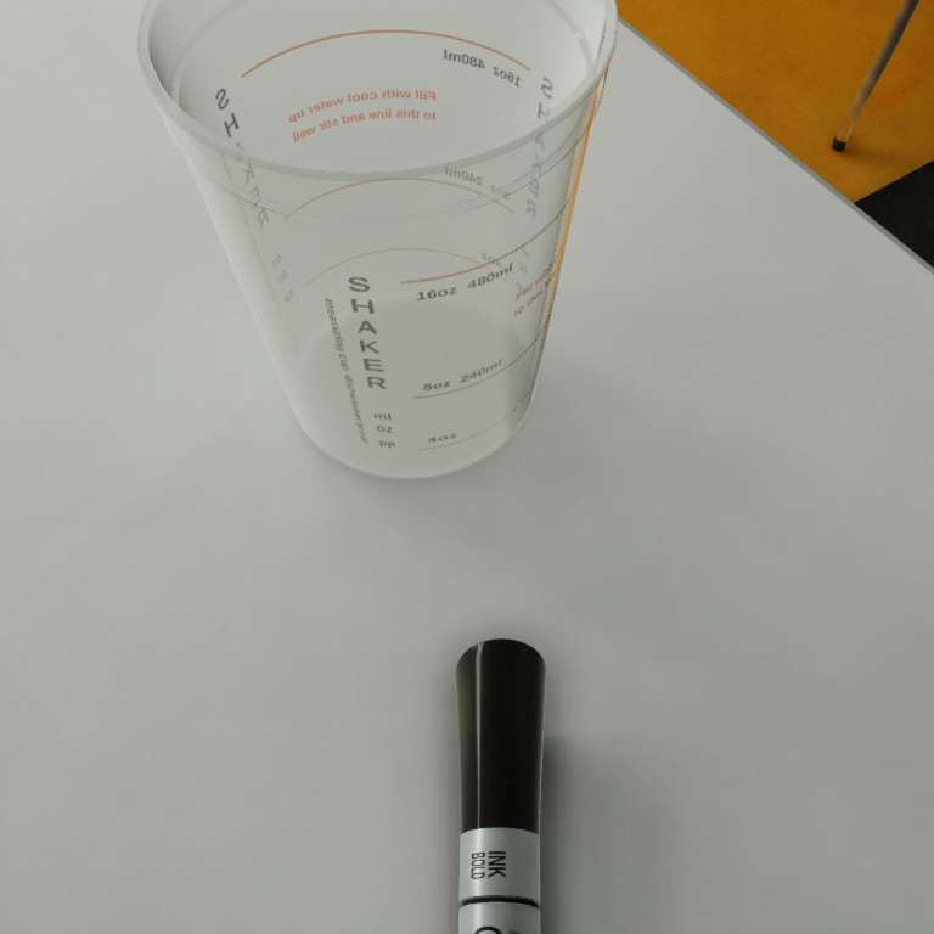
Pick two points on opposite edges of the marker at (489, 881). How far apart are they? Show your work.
Physical size ≈ 1.6 cm
Edges: (459, 881), (539, 881)
Size in the image = 539 - 459 = 80 px
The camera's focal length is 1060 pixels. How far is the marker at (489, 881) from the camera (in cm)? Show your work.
Depth = focal length · physical size / size in the image = 1060 · 1.6 / 80 = 21.2 cm
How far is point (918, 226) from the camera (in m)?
1.359
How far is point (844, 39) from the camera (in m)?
1.584
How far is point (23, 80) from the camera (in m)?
0.380
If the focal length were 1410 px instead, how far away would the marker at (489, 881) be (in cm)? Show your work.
Depth = focal length · physical size / size in the image = 1410 · 1.6 / 80 = 28.2 cm
